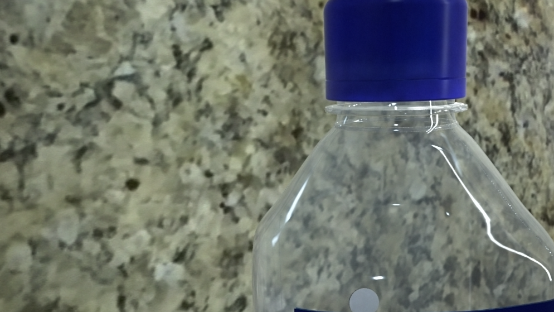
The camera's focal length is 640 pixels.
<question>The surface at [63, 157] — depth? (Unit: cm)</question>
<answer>26.4cm</answer>
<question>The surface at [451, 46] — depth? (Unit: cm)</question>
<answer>12.6cm</answer>
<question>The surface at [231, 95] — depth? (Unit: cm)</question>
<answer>28.5cm</answer>
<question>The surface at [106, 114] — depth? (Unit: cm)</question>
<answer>27.0cm</answer>
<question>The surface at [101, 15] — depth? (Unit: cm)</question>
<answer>27.0cm</answer>
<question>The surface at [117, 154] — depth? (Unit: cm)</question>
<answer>27.1cm</answer>
